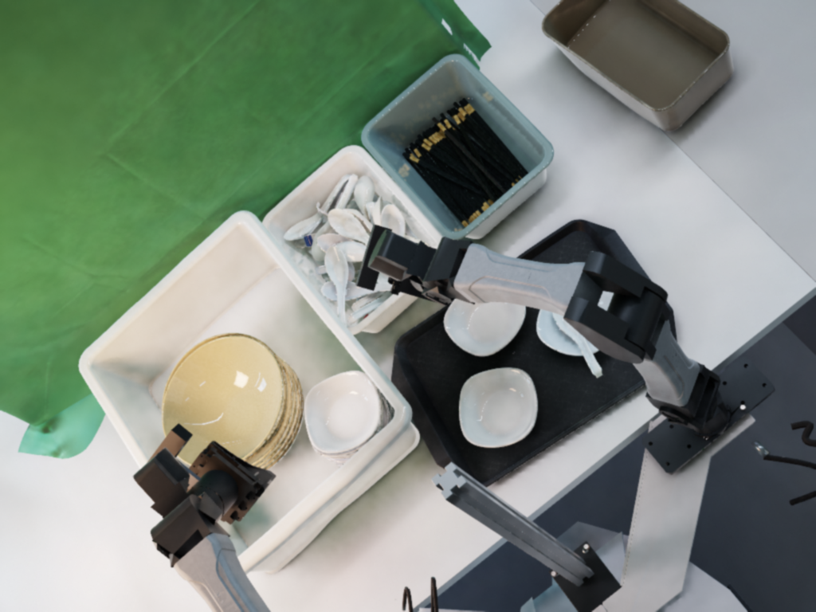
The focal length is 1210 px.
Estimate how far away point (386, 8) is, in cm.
195.5
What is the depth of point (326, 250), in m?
2.05
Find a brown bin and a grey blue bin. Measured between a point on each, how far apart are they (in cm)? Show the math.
Brown bin: pixel (641, 40), depth ~ 206.4 cm
Grey blue bin: pixel (465, 76), depth ~ 210.5 cm
Gap in the image plane ~ 30.1 cm
Depth gap = 210.5 - 206.4 = 4.1 cm
Straight-line distance = sqrt(gap in the image plane**2 + depth gap**2) = sqrt(30.1**2 + 4.1**2) = 30.4 cm
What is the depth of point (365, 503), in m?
1.94
